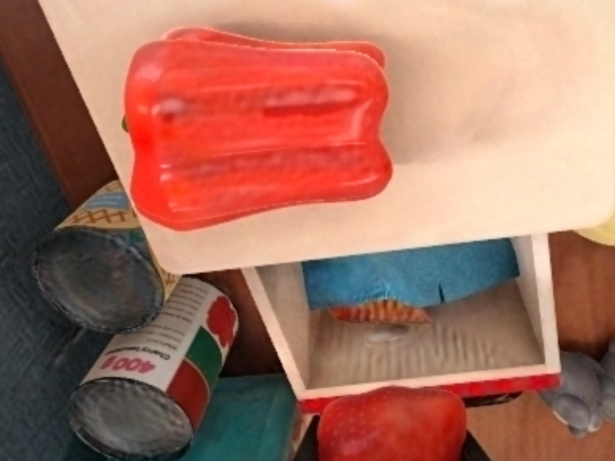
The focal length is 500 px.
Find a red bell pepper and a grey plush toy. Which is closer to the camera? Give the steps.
Red bell pepper: pixel (186, 124), depth ≈ 10.0 cm
Grey plush toy: pixel (590, 392), depth ≈ 28.1 cm
Depths: 10.0 < 28.1
Closer: red bell pepper
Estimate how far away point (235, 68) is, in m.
0.100
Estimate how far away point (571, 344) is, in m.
0.307
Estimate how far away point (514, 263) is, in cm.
22.8
